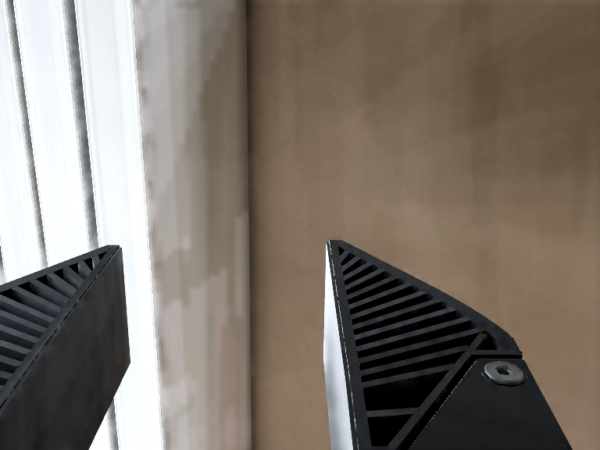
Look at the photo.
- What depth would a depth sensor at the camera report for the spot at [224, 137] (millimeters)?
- Roughly 194 millimeters
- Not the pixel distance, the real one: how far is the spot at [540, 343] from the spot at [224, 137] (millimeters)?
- Roughly 103 millimeters
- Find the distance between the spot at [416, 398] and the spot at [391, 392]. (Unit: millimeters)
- Roughly 4 millimeters
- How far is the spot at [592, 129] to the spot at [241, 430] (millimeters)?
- Roughly 153 millimeters
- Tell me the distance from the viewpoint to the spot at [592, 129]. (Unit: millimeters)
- Roughly 155 millimeters
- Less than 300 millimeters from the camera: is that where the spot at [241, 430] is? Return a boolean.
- True
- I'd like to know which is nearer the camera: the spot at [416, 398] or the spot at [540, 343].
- The spot at [416, 398]
